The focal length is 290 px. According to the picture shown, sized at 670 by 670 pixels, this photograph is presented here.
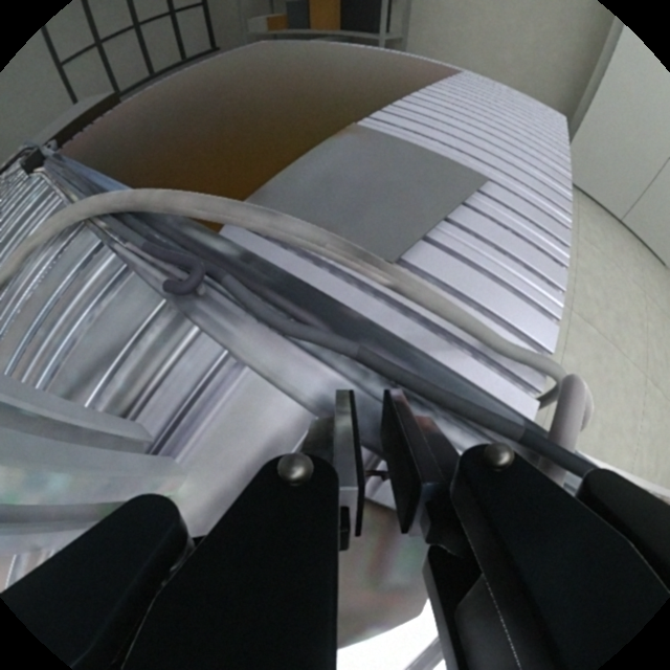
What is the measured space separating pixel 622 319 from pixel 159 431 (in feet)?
5.62

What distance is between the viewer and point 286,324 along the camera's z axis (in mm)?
98

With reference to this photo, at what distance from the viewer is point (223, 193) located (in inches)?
11.03

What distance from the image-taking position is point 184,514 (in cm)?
7.6

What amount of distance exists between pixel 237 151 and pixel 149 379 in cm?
34.6

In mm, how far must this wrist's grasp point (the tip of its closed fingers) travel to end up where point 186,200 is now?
125

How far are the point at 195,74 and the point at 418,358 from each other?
1004mm

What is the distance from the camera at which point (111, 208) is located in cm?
12.1

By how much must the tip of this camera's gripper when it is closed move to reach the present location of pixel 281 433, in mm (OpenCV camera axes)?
(-27, 7, 8)

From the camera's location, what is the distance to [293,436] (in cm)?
8.8

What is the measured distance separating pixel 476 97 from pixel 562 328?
91.7 centimetres

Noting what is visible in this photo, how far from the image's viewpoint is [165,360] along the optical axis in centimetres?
9.8

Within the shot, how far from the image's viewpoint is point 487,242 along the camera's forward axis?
0.26m

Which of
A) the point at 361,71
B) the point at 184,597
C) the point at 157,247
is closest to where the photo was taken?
the point at 184,597

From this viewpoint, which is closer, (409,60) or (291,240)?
(291,240)

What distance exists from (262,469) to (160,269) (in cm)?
11.5

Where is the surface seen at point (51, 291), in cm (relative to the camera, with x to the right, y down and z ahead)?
(-16.7, -2.6, 11.4)

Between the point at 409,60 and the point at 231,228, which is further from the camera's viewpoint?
the point at 409,60

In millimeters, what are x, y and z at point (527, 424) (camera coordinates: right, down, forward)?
(70, 33, 87)

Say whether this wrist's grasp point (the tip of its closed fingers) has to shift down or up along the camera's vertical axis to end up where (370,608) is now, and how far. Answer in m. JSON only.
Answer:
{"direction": "down", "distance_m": 0.057}

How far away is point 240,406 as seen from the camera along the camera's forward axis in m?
0.09

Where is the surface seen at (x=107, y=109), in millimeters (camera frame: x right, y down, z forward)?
(-746, -739, 543)

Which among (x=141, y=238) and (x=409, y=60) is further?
(x=409, y=60)

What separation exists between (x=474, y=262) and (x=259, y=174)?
249mm

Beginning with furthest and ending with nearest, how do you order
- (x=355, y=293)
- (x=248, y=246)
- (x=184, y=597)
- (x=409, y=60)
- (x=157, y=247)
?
(x=409, y=60)
(x=248, y=246)
(x=355, y=293)
(x=157, y=247)
(x=184, y=597)

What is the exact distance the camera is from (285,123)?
0.35m

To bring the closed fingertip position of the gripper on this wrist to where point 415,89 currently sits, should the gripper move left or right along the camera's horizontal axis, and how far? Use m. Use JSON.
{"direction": "right", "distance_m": 0.151}
